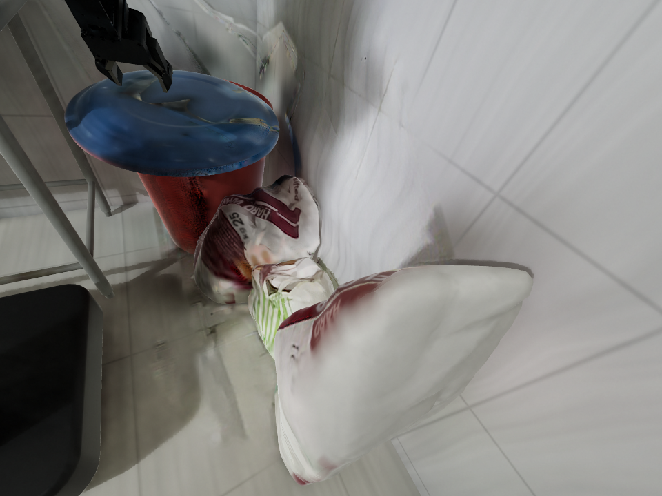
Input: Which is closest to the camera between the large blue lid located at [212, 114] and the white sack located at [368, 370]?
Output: white sack
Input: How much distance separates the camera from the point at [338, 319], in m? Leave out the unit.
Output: 0.372
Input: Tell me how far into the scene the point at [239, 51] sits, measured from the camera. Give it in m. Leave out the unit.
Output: 1.120
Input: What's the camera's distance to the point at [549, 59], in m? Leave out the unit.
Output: 0.344
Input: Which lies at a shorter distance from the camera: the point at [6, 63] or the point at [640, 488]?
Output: point at [640, 488]
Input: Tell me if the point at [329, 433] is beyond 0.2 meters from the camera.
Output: yes
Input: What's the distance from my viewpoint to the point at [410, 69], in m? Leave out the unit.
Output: 0.519
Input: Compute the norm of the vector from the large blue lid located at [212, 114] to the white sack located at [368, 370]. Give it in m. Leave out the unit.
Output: 0.792
